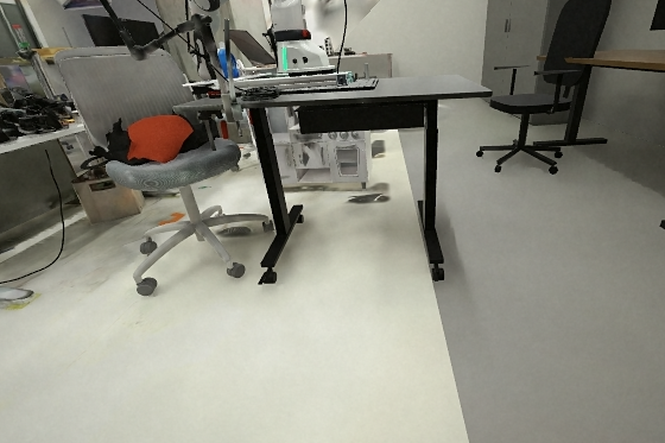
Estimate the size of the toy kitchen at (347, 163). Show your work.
True size ≈ 29.2 cm
Endpoints: (345, 140), (349, 182)
Apparent size = √((349 - 345)² + (182 - 140)²) = 42 px
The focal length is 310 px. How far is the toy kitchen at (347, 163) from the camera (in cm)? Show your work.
Depth = focal length · true size / apparent size = 310 · 29.2 / 42 = 215.5 cm
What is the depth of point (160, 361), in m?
1.048
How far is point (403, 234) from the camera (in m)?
1.641
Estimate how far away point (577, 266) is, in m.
1.320
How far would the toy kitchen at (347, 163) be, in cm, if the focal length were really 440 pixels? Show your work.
Depth = focal length · true size / apparent size = 440 · 29.2 / 42 = 305.9 cm
